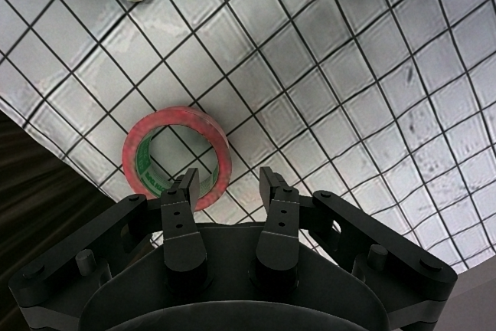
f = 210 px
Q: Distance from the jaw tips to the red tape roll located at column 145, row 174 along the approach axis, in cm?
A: about 5.6 cm
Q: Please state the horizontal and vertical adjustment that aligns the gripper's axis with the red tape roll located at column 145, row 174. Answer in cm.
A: left 8.6 cm, down 1.7 cm
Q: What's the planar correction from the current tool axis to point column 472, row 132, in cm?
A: right 27.0 cm, up 1.9 cm
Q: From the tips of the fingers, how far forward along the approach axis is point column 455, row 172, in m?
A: about 0.086 m
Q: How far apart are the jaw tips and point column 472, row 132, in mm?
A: about 284 mm
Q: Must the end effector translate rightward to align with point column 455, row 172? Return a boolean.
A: true
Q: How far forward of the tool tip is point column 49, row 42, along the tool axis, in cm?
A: about 8.4 cm
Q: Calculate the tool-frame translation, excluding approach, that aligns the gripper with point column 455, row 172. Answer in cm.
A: right 26.7 cm, down 2.7 cm
